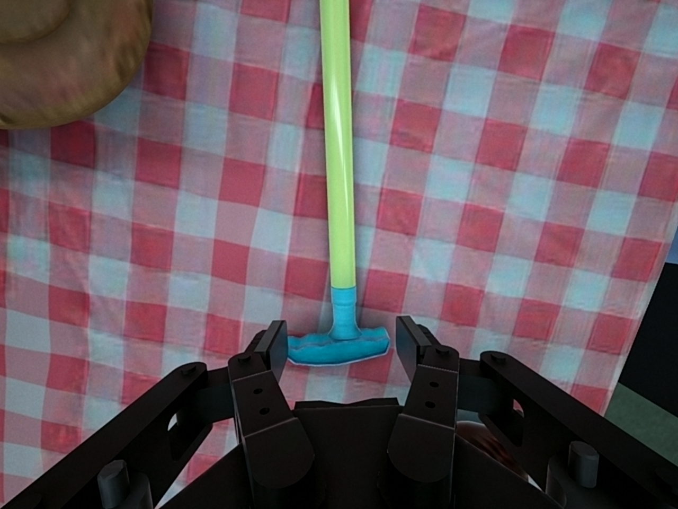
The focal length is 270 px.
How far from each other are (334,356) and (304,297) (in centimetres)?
4.9

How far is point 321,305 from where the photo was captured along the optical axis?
211 mm

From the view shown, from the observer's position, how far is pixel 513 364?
9.5 centimetres

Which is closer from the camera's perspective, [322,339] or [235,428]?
[235,428]

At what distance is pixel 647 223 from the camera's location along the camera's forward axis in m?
0.204

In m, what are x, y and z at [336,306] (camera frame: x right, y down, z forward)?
(-0.002, 0.036, 0.192)

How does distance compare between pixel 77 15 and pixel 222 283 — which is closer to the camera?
pixel 77 15

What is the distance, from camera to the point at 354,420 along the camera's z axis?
0.240ft

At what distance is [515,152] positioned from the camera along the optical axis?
0.196 m

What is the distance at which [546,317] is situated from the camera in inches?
8.43

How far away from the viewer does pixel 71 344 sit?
214 millimetres

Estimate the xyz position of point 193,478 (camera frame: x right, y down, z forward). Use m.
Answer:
(-0.124, 0.190, 0.232)

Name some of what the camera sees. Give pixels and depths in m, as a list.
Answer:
- yellow green rod [336,32]: 0.162 m

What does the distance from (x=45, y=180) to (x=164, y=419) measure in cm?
22.2

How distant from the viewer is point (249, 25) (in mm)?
182

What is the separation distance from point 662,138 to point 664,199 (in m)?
0.044

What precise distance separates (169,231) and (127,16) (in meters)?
0.123

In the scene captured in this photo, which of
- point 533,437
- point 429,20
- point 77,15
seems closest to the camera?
point 533,437
